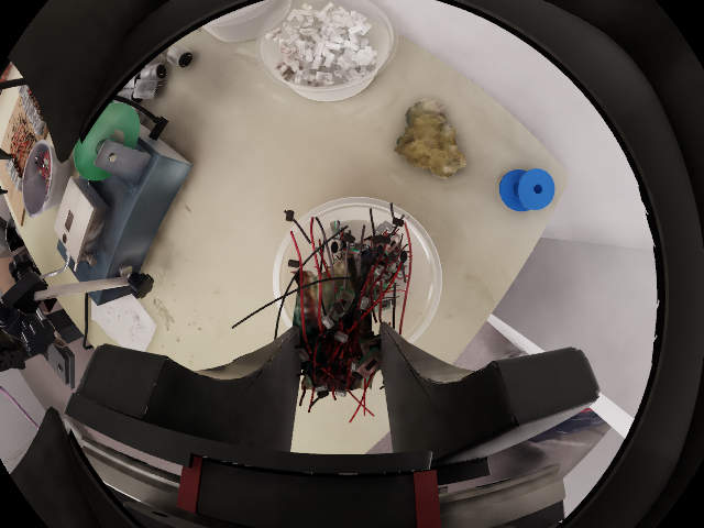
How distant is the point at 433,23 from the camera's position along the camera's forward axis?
192 mm

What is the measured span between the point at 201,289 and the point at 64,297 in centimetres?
32.1

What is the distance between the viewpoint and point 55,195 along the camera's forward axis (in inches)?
9.06

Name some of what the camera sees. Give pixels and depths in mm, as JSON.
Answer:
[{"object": "loose motor", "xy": [184, 56], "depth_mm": 220}, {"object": "blue soldering station", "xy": [129, 217], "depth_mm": 200}, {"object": "bowl", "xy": [56, 174], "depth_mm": 219}]

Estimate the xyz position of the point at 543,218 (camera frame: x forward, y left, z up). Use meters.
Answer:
(0.259, -0.217, 0.052)

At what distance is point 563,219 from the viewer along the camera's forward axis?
35.4 cm

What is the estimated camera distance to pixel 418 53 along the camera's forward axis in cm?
23.6

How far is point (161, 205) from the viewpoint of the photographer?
239 millimetres

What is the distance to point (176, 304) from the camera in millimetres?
279

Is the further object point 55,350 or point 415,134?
point 55,350

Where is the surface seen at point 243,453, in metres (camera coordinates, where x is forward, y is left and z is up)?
(0.025, 0.013, -0.022)

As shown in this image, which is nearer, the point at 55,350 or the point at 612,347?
the point at 612,347

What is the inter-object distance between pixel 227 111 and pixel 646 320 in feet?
1.76

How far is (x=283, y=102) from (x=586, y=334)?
473 millimetres

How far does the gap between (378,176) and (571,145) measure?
22.0 cm

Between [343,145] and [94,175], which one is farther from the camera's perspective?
[343,145]

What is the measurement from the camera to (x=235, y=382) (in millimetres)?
60

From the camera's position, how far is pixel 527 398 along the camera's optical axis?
0.095ft
